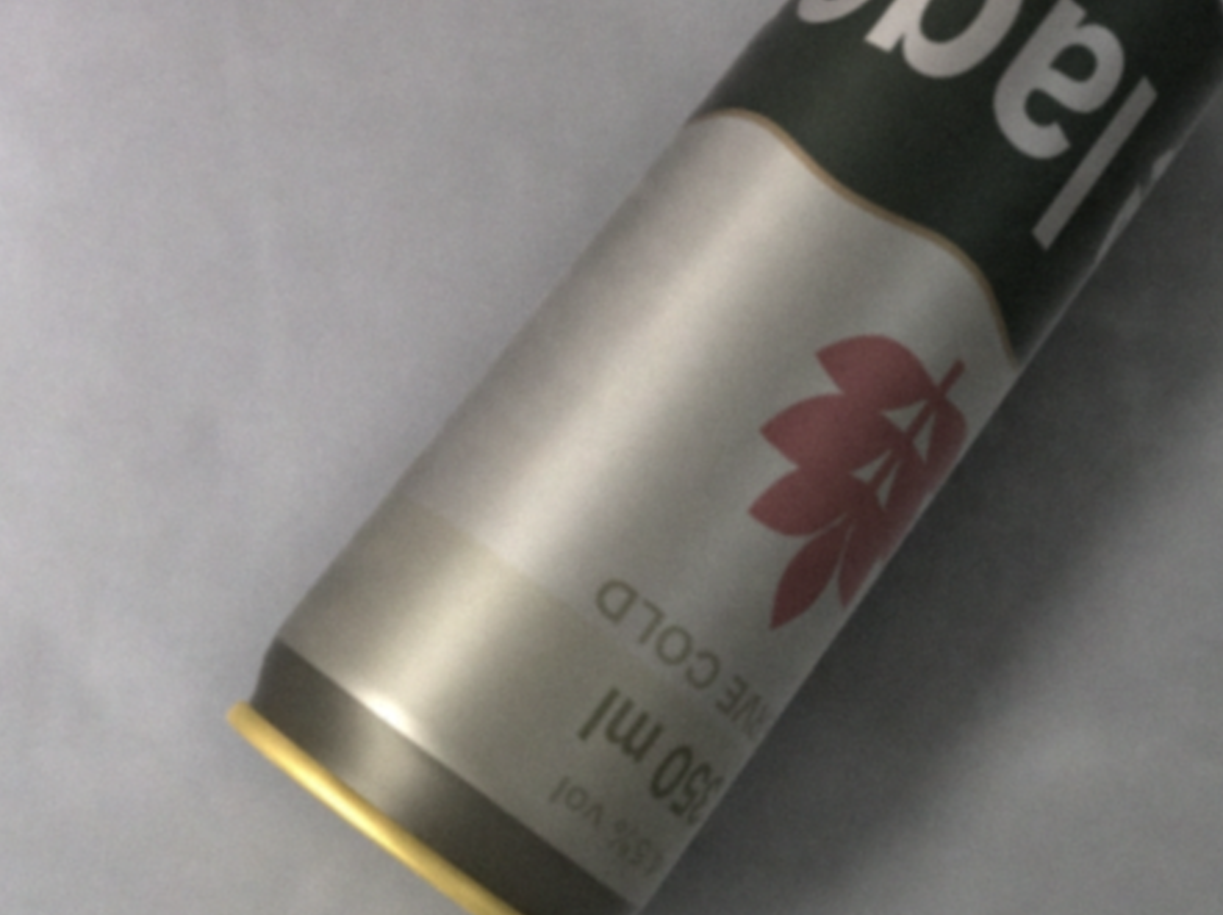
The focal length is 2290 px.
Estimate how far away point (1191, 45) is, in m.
0.307
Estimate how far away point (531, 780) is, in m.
0.259
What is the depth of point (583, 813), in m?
0.262
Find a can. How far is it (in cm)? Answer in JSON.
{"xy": [608, 628], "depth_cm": 26.5}
